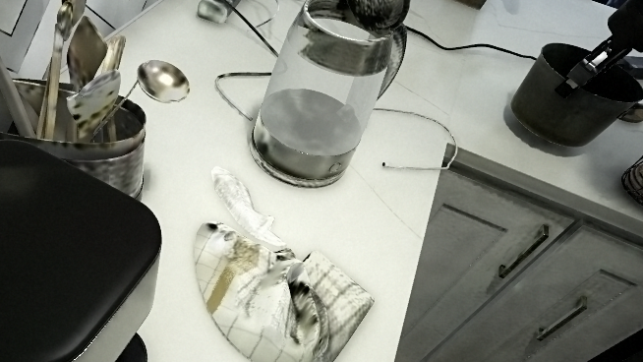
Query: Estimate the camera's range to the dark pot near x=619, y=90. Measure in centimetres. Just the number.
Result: 100.0
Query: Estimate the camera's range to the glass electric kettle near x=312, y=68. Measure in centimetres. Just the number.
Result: 63.1
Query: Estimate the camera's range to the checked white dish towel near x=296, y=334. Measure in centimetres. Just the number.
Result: 56.5
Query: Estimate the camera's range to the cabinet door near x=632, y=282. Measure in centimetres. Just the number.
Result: 104.3
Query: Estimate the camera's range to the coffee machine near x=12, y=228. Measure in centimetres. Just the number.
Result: 28.9
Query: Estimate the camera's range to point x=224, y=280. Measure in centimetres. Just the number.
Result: 58.2
